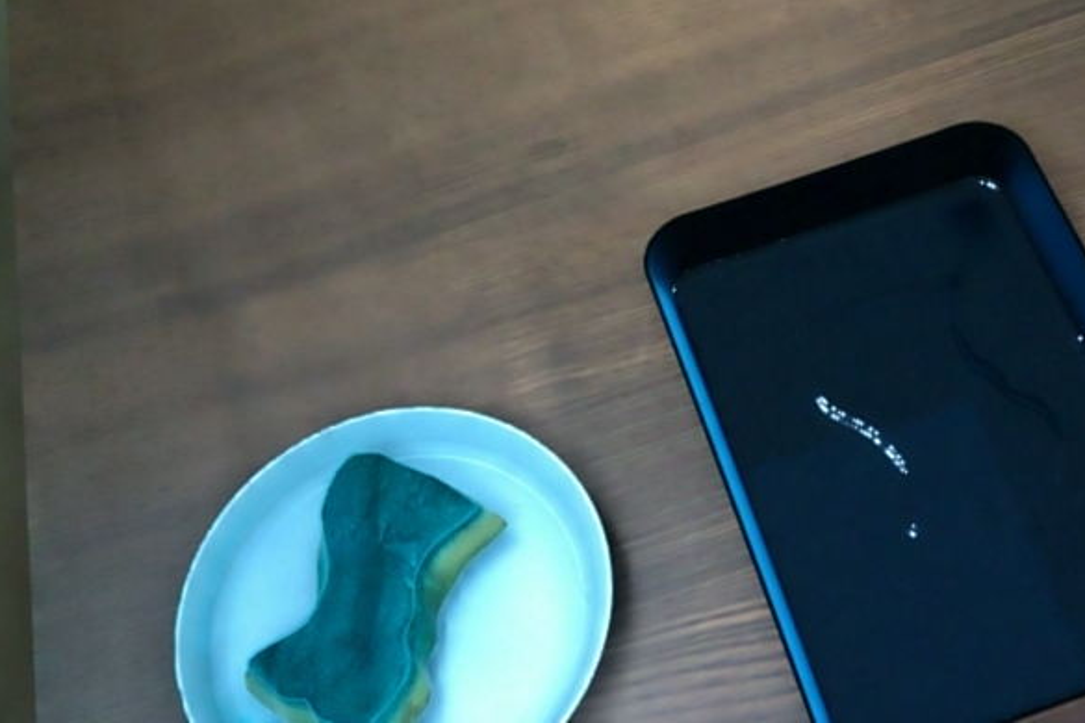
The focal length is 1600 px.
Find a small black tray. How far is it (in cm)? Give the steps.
Pixel: (941, 406)
Opposite edges: (857, 157), (1062, 711)
Apparent size = √((1062 - 857)² + (711 - 157)²) = 591 px
Actual size ≈ 26.6 cm
Distance = focal length × actual size / apparent size = 1600 × 26.6 / 591 = 72.0 cm
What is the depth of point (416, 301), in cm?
77.9
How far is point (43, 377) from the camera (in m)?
0.78
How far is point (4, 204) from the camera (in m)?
0.82
